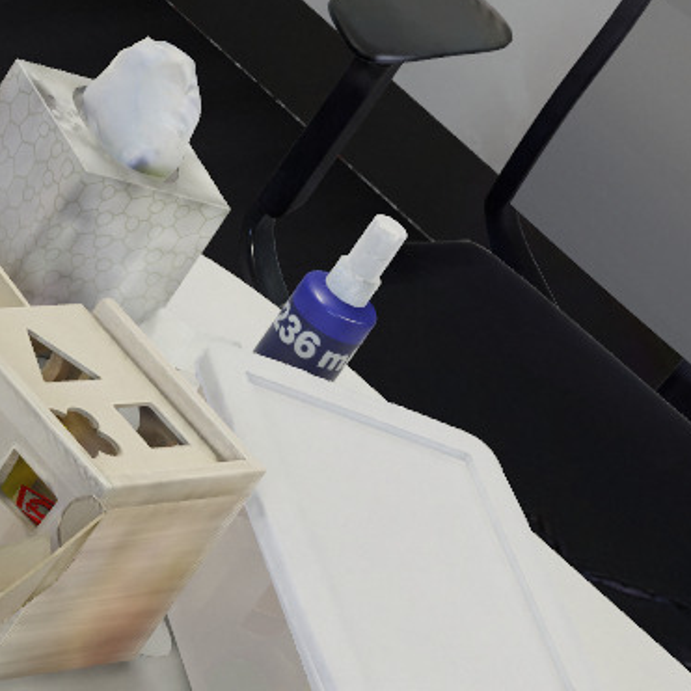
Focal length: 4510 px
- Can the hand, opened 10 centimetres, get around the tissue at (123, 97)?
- Yep.
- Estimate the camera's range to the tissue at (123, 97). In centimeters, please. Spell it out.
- Two hundred sixty-two centimetres.
